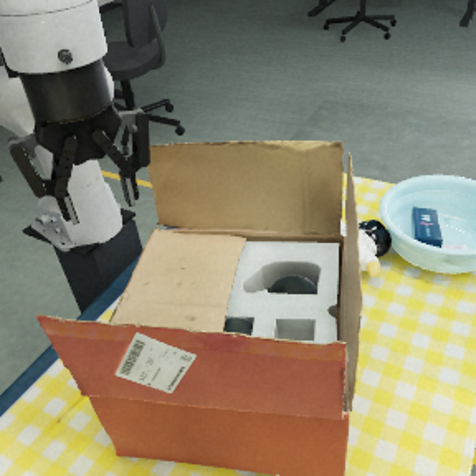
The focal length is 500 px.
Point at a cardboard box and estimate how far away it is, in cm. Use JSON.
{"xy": [180, 349], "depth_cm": 49.4}
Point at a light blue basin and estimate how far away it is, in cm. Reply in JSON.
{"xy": [461, 223], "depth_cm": 106.8}
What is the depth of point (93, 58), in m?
0.430
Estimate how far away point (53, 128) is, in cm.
47.1
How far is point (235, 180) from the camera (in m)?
0.790
